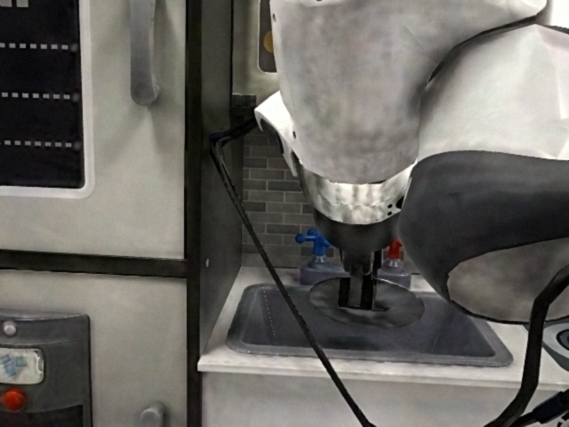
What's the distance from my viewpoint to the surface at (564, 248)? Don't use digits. Two hundred nine millimetres
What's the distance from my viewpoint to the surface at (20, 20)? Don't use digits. Four hundred forty-two millimetres
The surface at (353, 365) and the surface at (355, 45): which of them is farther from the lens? The surface at (353, 365)
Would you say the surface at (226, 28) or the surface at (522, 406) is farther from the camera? The surface at (226, 28)
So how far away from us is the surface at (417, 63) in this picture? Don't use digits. Two hundred seventy-four millimetres
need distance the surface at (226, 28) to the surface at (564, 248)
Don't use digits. Four hundred nineteen millimetres
